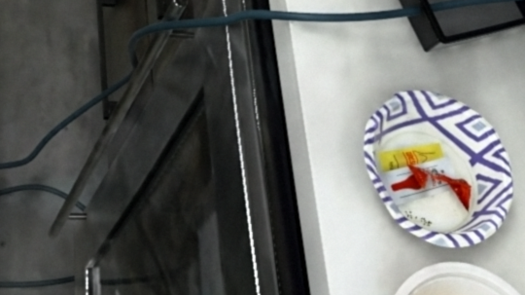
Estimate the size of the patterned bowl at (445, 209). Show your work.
Physical size ≈ 15.3 cm
Opposite edges: (397, 92), (482, 241)
Size in pixels = √((482 − 397)² + (241 − 92)²) = 172 px
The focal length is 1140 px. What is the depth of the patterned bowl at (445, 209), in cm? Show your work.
Distance from the camera = focal length × physical size ÷ size in pixels = 1140 × 15.3 ÷ 172 = 101.4 cm
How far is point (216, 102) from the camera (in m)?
1.12
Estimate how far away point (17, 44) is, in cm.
191.0
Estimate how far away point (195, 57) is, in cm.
119.3
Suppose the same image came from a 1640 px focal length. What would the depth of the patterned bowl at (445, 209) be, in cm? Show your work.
Distance from the camera = focal length × physical size ÷ size in pixels = 1640 × 15.3 ÷ 172 = 145.9 cm
